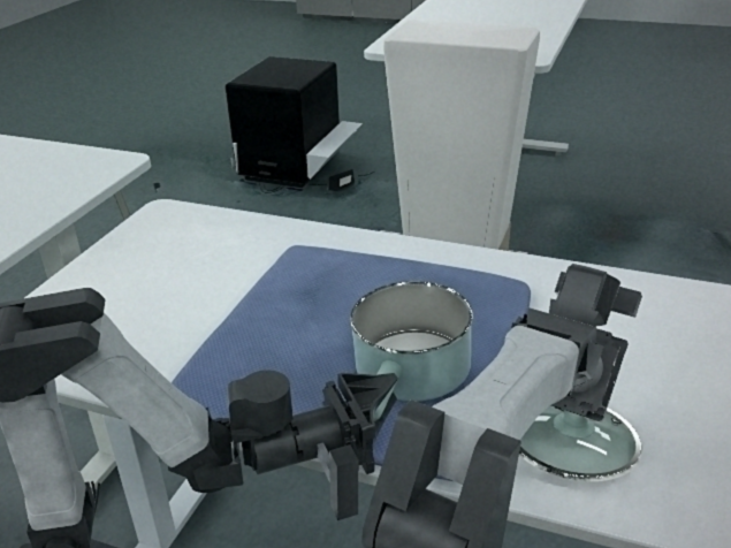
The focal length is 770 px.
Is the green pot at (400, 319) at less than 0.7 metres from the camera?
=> No
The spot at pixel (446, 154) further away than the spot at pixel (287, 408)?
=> Yes
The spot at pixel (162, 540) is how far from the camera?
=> About 1.72 metres
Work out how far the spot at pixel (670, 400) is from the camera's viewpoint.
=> About 1.07 metres
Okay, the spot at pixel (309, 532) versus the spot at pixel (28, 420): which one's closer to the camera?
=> The spot at pixel (28, 420)
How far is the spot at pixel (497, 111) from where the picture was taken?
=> About 2.19 metres
